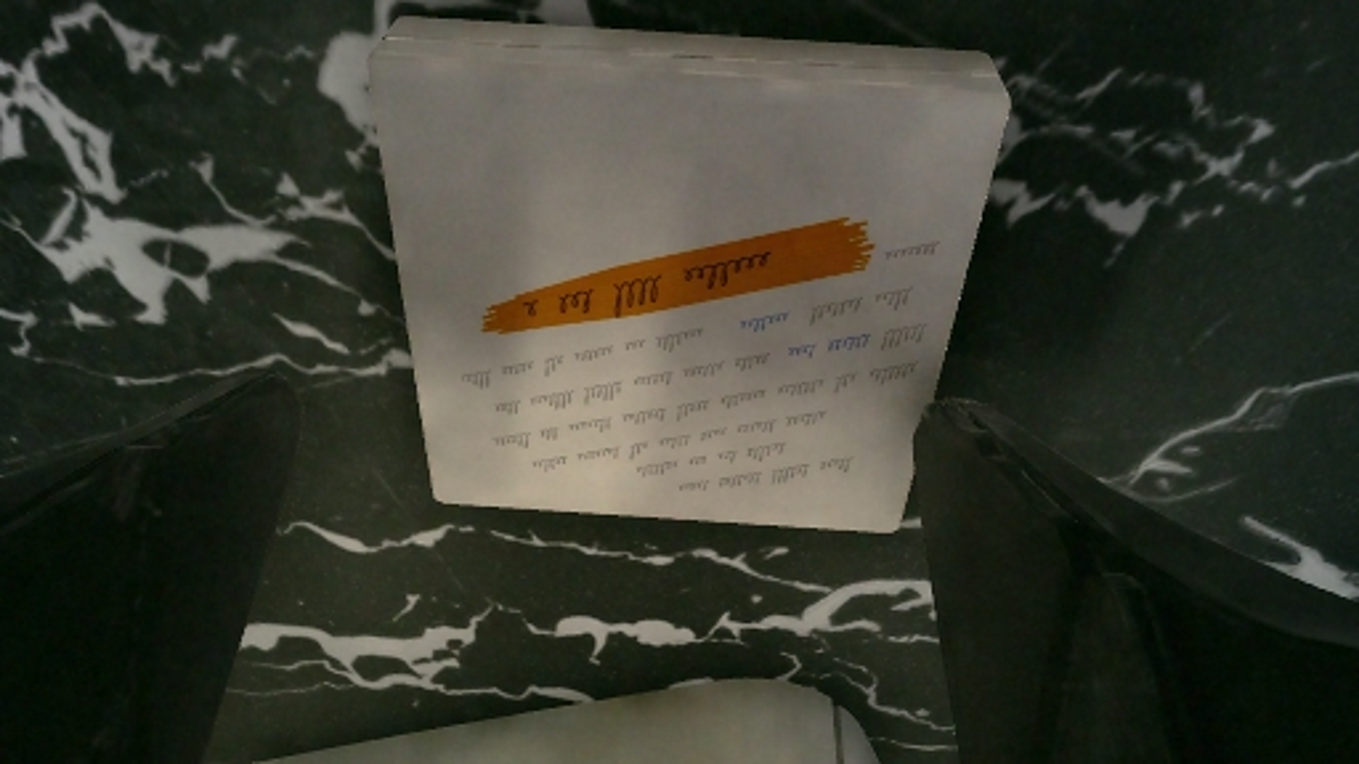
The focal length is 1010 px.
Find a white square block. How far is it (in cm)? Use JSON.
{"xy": [755, 293], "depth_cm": 14.0}
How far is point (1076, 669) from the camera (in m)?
0.093
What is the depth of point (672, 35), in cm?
13.0
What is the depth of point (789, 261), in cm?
13.6
